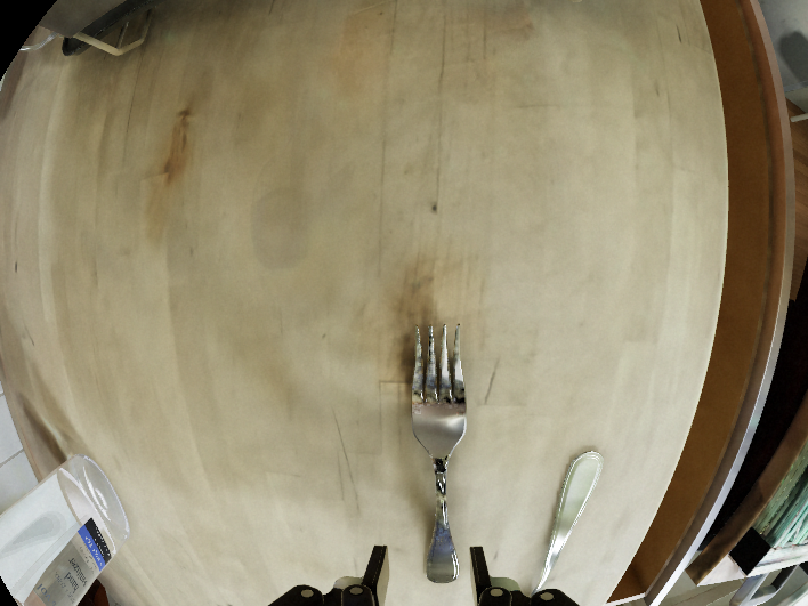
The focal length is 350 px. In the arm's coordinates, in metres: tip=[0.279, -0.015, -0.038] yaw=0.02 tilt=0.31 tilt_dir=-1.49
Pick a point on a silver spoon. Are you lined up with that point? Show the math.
Silver spoon: pixel (589, 471)
Going straight down, the gripper lands at: (428, 521)
Offset right in the picture ≈ 0.090 m
Offset up in the picture ≈ 0.032 m
Picture right, in the arm's axes = (cos(yaw), sin(yaw)) = (cos(0.02), sin(0.02)) = (1.000, 0.020)
Picture up, in the arm's axes = (-sin(yaw), cos(yaw)) = (-0.020, 1.000)
Move = offset right · picture right + offset up · picture up = 0.090 · (1.000, 0.020) + 0.032 · (-0.020, 1.000) = (0.089, 0.034) m
Target = tip + move = (0.279, -0.015) + (0.089, 0.034) = (0.368, 0.019) m
Distance to move = √(0.089² + 0.034²) = 0.095 m
Lined up (within 0.02 m)? 0.095 ≥ 0.02, so no
